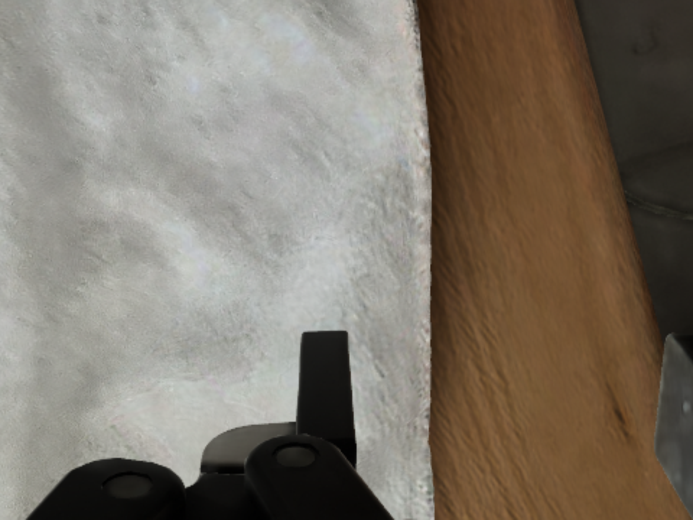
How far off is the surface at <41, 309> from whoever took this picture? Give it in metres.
0.268 m
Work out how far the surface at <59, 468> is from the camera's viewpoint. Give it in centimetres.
28.7 cm
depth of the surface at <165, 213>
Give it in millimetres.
268 mm
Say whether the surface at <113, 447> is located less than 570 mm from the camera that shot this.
Yes
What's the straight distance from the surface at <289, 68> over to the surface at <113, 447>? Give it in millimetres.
113 mm
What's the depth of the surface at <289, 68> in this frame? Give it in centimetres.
25.7 cm
